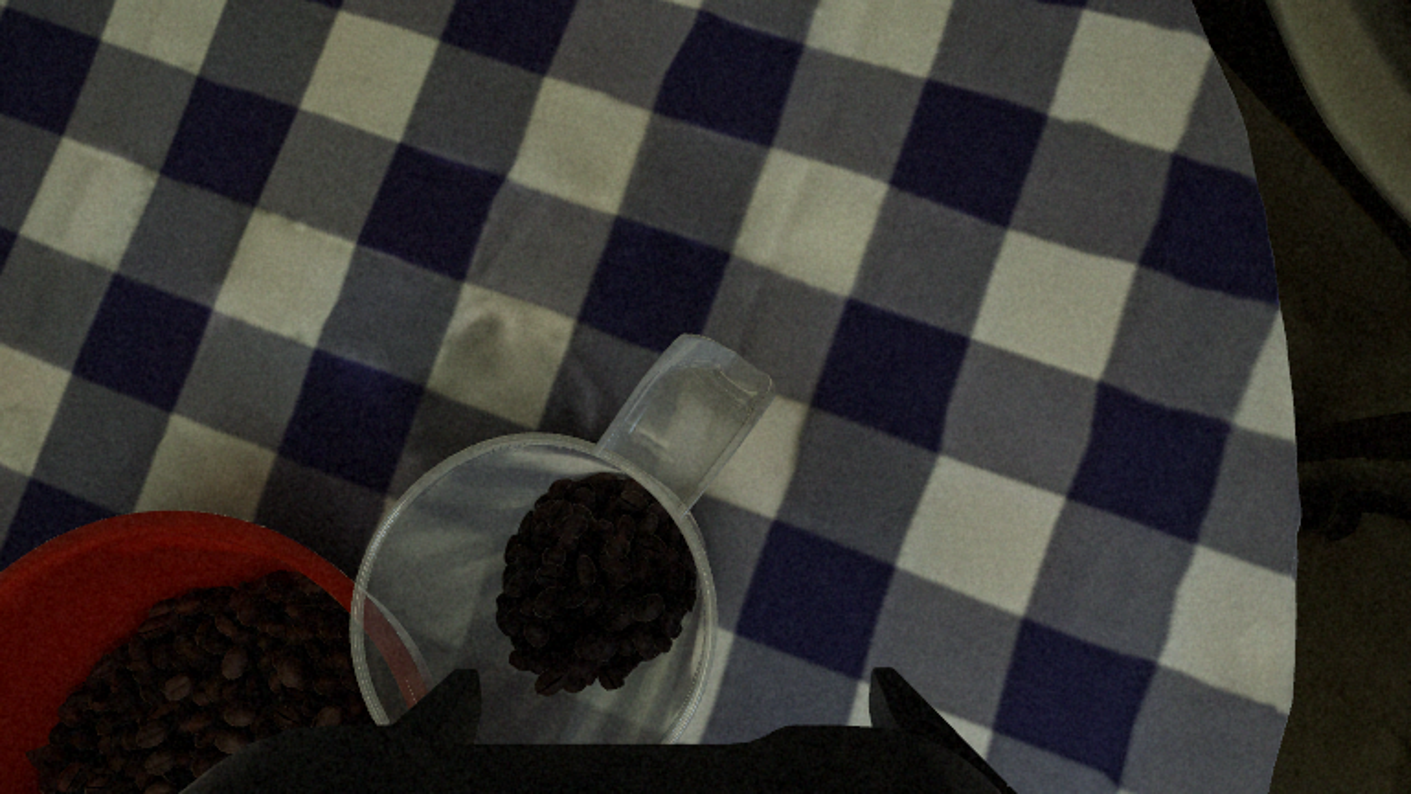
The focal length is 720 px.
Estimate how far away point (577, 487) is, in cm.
23.3
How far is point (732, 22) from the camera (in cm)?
25.8
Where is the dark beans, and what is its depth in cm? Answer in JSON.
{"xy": [592, 583], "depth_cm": 21.3}
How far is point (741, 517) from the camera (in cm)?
24.3
